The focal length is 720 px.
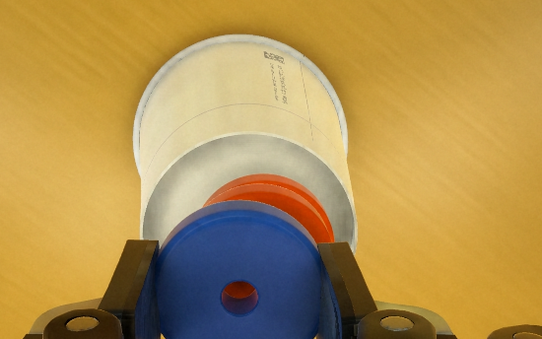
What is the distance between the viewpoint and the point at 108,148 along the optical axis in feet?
0.981

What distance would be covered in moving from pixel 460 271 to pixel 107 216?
157 millimetres

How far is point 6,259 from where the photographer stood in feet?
1.016

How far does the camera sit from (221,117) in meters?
0.202

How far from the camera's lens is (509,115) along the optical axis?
306 millimetres

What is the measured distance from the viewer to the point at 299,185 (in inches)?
7.43

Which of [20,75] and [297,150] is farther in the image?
[20,75]

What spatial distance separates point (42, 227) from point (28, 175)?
24 mm

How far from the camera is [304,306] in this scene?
0.149 m

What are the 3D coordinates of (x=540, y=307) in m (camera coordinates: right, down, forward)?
(0.122, 0.063, 0.332)

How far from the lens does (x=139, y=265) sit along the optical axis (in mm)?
137

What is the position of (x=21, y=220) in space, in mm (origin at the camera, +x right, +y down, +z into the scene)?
(-107, 22, 305)

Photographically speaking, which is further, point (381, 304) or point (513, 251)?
point (513, 251)

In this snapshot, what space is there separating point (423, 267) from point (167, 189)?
0.161 meters

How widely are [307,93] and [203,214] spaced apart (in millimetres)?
113

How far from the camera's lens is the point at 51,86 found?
291 millimetres

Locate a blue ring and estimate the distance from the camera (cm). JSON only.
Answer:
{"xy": [224, 246], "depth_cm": 14.5}

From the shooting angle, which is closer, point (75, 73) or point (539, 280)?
point (75, 73)
